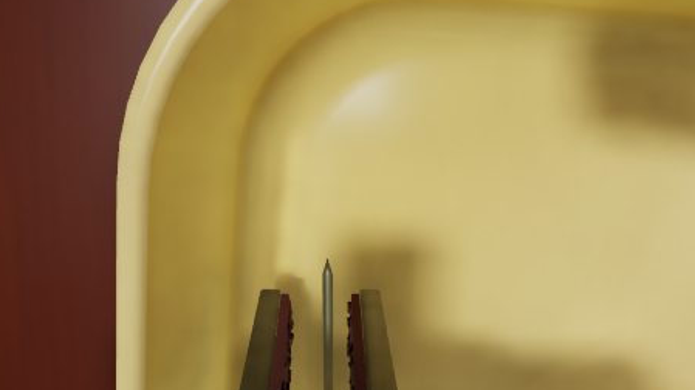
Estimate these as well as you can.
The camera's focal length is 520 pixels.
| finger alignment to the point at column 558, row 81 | Right by 6 centimetres and up by 6 centimetres. |
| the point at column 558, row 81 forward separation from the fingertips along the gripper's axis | 3 centimetres. |
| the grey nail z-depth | 15 centimetres. |
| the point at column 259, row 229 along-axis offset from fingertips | 2 centimetres. |
